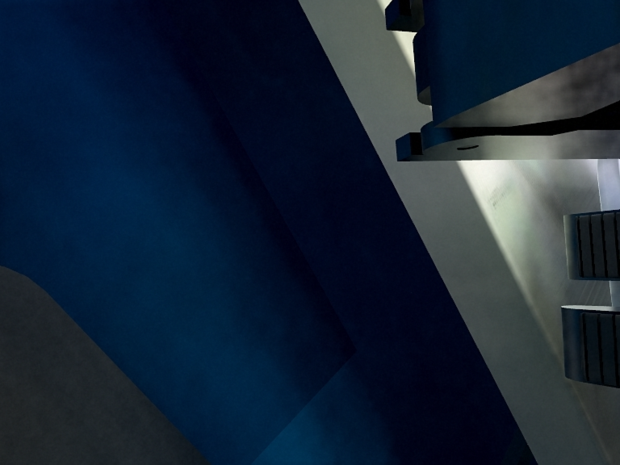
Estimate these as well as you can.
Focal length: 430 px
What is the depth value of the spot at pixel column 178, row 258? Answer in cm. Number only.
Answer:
83.6
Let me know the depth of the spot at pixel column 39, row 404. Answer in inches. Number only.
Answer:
13.0
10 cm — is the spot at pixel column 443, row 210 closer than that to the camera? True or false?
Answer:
false
